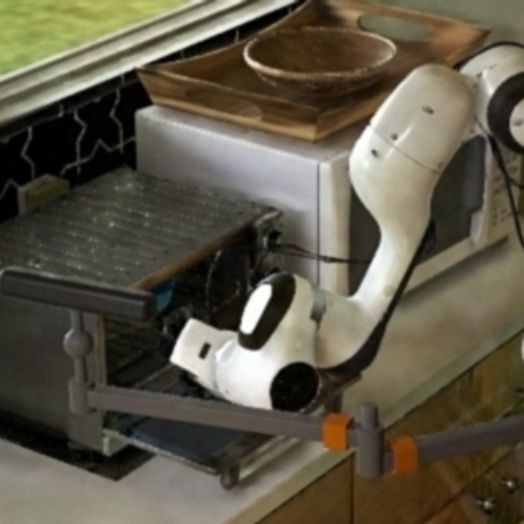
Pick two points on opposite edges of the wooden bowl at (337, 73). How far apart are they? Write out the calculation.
Actual size ~ 23.9 cm
Edge pixels: (246, 61), (396, 61)
Size in the image = 396 - 246 = 150 px
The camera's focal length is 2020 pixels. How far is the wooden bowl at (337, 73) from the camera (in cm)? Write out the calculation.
Distance from the camera = focal length * actual size / size in the image = 2020 * 23.9 / 150 = 321.9 cm
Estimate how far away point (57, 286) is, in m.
2.097
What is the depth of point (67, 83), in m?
3.264
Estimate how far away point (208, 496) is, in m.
2.719
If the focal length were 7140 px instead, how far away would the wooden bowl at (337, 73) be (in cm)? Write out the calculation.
Distance from the camera = focal length * actual size / size in the image = 7140 * 23.9 / 150 = 1137.6 cm
